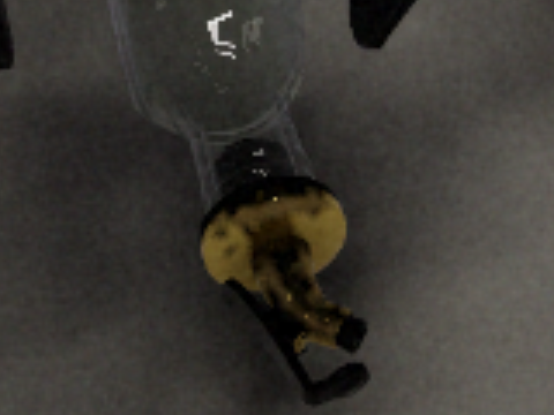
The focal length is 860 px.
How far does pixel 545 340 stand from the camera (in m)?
0.23

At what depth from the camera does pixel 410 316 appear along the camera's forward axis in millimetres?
235

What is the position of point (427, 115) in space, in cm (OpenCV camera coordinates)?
(5.3, -3.2, 29.3)

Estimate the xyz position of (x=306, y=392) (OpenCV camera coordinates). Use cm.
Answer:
(0.7, 3.9, 18.4)

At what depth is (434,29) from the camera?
0.33 meters

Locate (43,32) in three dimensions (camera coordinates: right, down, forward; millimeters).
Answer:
(-82, -63, 316)

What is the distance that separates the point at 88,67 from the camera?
303 mm

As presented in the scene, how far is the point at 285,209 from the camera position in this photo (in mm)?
201

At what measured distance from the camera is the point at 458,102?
299 millimetres

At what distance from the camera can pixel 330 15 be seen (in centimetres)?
33.2

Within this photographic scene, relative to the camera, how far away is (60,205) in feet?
0.85

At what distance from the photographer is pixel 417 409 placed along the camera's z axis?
215 millimetres
